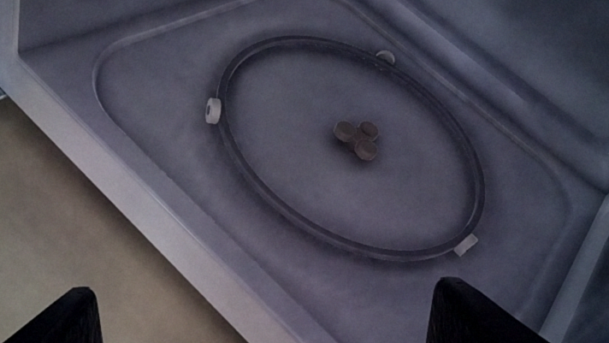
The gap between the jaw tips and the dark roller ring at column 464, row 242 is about 0.211 metres.
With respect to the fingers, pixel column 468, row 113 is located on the right.
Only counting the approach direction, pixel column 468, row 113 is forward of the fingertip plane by 0.284 metres.
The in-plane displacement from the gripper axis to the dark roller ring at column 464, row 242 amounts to 0.107 metres right and 0.074 metres down.
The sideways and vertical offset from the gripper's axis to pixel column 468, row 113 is 0.144 metres right and 0.035 metres down.
